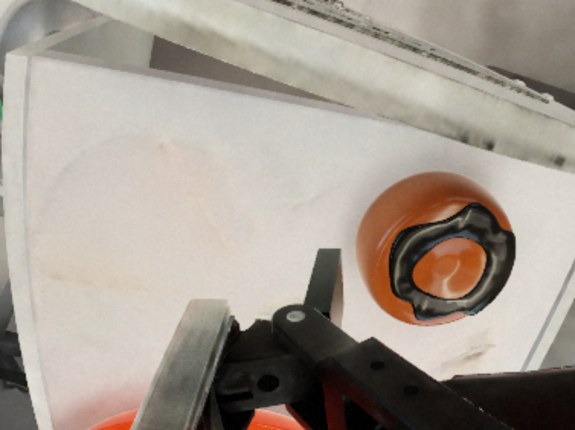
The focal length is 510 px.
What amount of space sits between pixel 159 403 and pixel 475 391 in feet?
0.19

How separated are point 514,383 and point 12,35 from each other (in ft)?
1.94

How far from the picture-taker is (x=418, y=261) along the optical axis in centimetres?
17.1

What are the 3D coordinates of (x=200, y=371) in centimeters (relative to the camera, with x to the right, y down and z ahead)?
(-1.7, 2.9, 9.3)

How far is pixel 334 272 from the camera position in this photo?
14.1 centimetres

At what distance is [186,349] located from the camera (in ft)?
0.33

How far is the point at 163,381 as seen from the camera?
3.55 inches

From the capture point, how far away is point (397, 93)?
0.12m

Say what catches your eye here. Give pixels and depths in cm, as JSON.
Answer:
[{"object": "brown toy donut", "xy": [403, 240], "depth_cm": 16.5}, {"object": "long white panel", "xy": [433, 81], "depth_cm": 11.6}]

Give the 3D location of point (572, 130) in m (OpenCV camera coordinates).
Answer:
(0.082, -0.024, 0.130)

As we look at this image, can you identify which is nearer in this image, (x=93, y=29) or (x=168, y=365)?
(x=168, y=365)

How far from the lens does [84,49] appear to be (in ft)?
0.70

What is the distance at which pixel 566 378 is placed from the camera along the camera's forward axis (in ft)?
0.28

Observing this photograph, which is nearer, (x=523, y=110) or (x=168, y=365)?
(x=168, y=365)

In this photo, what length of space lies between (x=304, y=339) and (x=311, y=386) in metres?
0.02

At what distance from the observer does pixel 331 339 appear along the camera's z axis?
106mm
